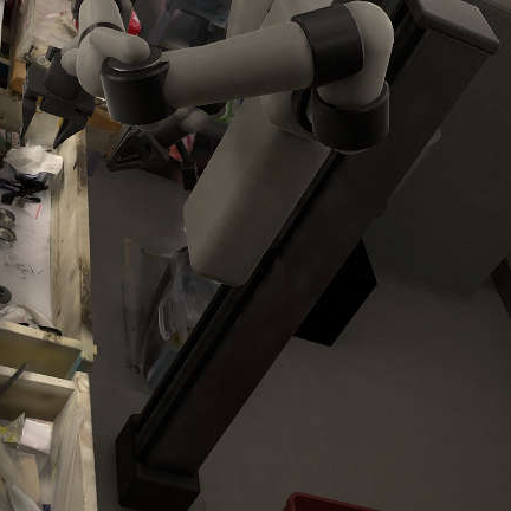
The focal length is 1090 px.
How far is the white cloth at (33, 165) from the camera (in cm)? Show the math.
Actual size ≈ 9.8 cm
Edge pixels: (3, 162), (61, 168)
Size in the image = sqrt((61 - 3)^2 + (168 - 162)^2) = 58 px
Distance from the camera = focal length * actual size / size in the image = 1090 * 9.8 / 58 = 184.2 cm
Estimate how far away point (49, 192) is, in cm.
189.4
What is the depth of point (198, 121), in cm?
173.0
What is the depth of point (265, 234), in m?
1.555
